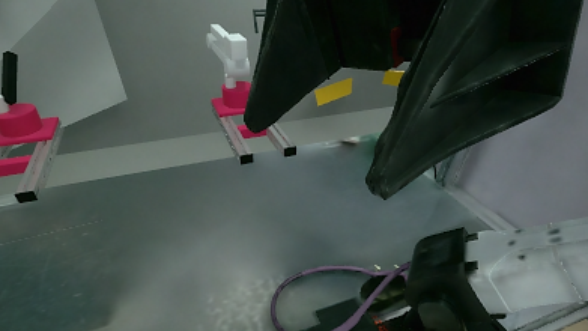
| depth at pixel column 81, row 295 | 15.6 in |
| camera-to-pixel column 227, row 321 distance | 15.3 in |
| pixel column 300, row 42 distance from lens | 7.5 in |
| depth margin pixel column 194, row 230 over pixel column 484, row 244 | 8.2 in |
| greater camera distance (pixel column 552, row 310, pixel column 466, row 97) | pixel column 552, row 310 |
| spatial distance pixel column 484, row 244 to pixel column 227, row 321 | 12.0 in |
